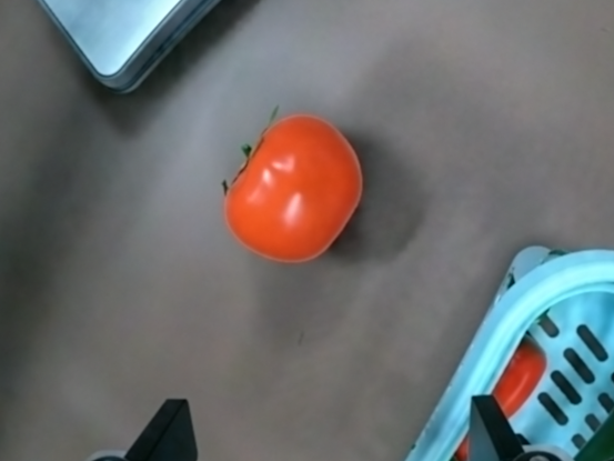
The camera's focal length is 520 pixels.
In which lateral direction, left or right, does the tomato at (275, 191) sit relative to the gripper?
It's left for the tomato at (275, 191).
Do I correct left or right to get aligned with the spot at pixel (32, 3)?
Left!
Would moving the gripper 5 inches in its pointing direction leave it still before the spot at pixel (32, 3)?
yes
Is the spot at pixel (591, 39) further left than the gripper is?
no
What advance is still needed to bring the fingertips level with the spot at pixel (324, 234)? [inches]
Around 4.7 inches to go.
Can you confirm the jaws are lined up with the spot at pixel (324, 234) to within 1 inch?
no
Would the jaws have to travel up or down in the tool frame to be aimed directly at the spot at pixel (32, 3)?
Shift up.
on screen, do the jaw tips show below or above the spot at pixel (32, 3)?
In the frame, the jaw tips are below the spot at pixel (32, 3).
